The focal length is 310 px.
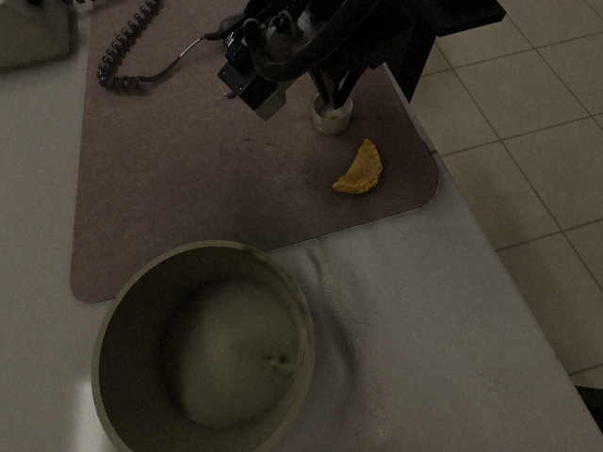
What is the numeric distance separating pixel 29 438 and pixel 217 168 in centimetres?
28.8

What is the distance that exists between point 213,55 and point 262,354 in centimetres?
37.7

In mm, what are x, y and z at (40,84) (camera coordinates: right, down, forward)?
(-340, -184, 406)

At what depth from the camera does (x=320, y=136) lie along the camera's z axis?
36.1cm

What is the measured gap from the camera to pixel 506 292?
291mm

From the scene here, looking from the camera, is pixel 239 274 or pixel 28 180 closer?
pixel 239 274

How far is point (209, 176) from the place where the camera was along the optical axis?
0.344 meters

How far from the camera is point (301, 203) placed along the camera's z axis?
1.079 ft

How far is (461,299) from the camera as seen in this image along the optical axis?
29.0cm

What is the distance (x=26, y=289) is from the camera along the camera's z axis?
305 mm

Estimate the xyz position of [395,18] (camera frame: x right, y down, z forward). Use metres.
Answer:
(0.074, -0.163, 0.245)

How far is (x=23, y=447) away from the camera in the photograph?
0.839ft

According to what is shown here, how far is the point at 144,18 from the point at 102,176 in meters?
0.251

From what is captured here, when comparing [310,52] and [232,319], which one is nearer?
[310,52]

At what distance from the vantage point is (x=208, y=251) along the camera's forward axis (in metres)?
0.247

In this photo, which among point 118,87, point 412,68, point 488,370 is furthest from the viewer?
point 412,68

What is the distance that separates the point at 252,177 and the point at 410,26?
0.199m
